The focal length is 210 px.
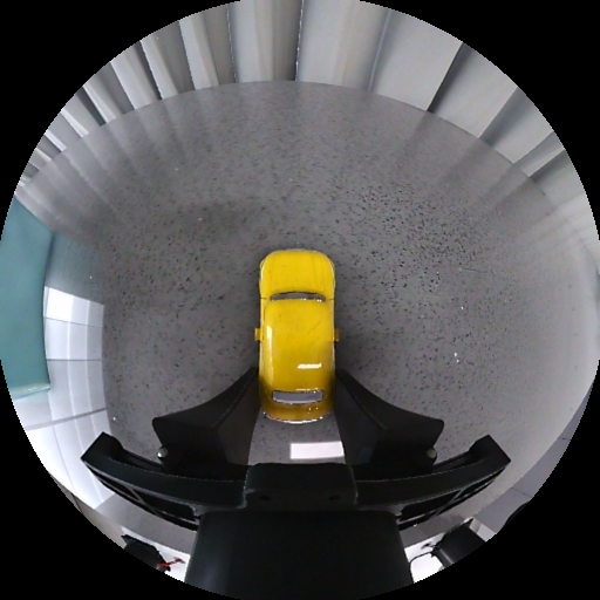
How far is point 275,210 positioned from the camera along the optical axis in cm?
15.3

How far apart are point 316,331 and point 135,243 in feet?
0.560

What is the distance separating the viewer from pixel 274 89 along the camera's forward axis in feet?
0.666

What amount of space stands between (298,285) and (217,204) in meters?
0.104

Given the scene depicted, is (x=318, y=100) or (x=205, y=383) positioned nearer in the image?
(x=205, y=383)

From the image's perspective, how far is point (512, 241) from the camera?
0.578ft

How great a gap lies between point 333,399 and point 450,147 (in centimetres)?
37.5

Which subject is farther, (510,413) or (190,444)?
(510,413)

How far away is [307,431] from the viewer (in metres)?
0.122

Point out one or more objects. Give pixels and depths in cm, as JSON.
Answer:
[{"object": "yellow toy car", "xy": [298, 363], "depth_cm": 9.3}]

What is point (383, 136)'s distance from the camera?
0.616 feet

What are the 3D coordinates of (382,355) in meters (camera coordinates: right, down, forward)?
(0.058, 0.039, 0.135)

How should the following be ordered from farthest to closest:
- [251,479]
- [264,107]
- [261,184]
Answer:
[264,107], [261,184], [251,479]

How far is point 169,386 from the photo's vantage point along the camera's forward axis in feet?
0.396

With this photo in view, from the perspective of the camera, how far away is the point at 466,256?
6.29 inches

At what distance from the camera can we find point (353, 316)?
0.140m

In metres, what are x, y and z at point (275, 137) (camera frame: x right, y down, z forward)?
(-0.025, -0.169, 0.173)

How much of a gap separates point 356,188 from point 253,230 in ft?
0.322
